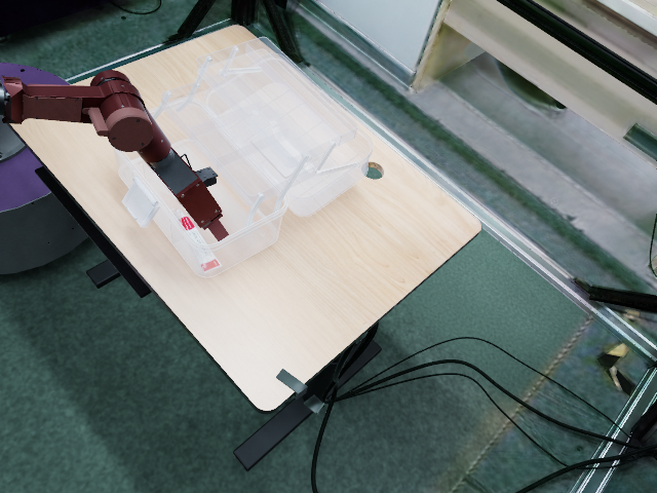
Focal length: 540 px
<question>Give me the range from the camera to the surface at [47, 128]. (Unit: cm)</question>
<answer>105.6 centimetres</answer>
<question>what is distance of the surface at [70, 326] to the camera
(Unit: cm)</question>
<answer>146.8 centimetres</answer>
<question>distance from camera to the surface at [146, 410] (cm)?</question>
<answer>137.7 centimetres</answer>
<question>How far is the surface at [426, 71] from where the picture was taken (cm)?</question>
<answer>222.7 centimetres</answer>
